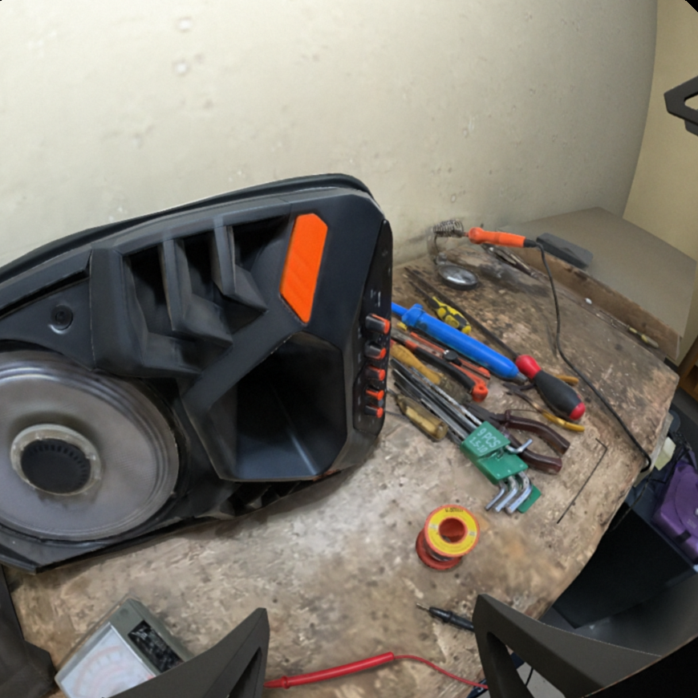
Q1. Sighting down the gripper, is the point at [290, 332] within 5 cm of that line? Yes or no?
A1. No

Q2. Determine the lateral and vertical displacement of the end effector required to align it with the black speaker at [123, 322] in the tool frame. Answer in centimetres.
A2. Left: 11.4 cm; up: 10.4 cm

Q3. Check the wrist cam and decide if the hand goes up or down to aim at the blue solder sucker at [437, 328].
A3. Up

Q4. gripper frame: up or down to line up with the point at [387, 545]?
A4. Down

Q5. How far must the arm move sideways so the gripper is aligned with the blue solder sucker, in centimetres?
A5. Right: 11.9 cm

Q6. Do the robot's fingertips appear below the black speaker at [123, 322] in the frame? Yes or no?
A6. Yes

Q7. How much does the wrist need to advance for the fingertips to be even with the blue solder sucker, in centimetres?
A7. Approximately 37.8 cm

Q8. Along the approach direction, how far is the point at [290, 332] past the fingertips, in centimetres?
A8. Approximately 8.7 cm

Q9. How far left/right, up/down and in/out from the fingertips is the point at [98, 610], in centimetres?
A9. Left: 24.1 cm; down: 15.0 cm; forward: 9.8 cm

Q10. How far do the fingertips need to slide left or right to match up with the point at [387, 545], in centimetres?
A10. Right: 2.9 cm

